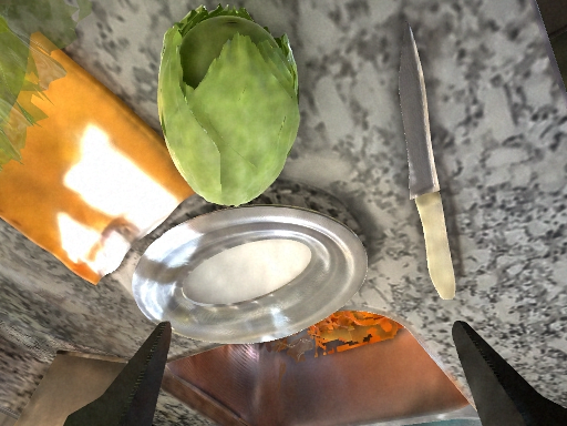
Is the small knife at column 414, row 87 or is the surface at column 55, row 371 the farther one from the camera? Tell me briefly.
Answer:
The surface at column 55, row 371 is further away.
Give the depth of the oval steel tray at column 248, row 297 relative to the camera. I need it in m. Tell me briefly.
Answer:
0.337 meters.
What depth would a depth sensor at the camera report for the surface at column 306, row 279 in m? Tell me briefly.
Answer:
I'd say 0.306 meters.
